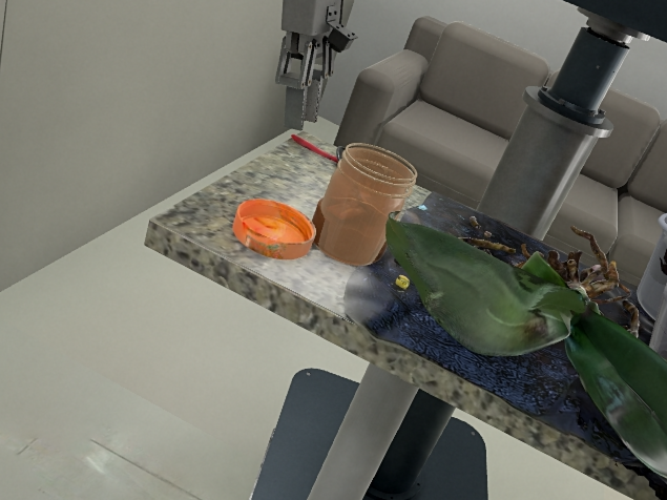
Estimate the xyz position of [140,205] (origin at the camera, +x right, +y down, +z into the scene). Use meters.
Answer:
(-0.709, -0.165, 2.638)

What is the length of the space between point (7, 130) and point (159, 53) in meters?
0.624

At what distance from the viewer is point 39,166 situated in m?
1.978

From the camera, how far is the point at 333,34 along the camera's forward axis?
2.680 ft

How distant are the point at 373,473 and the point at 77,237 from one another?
5.867 ft

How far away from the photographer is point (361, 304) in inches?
25.11

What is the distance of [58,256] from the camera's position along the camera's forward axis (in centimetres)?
228.9

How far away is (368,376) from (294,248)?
0.181m

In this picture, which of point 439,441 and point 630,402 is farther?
point 439,441

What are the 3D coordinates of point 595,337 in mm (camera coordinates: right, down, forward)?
(232, 78, 611)

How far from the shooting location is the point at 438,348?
0.621 metres

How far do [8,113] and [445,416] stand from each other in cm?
127.0

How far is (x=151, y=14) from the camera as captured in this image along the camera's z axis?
2.120 m

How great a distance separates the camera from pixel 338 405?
175.6cm

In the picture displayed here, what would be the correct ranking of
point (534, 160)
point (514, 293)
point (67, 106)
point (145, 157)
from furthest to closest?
point (145, 157)
point (67, 106)
point (534, 160)
point (514, 293)

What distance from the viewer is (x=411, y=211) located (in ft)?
2.743

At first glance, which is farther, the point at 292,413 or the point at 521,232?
the point at 292,413

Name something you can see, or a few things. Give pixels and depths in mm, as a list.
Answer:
- green orchid plant (631, 396): 547 mm
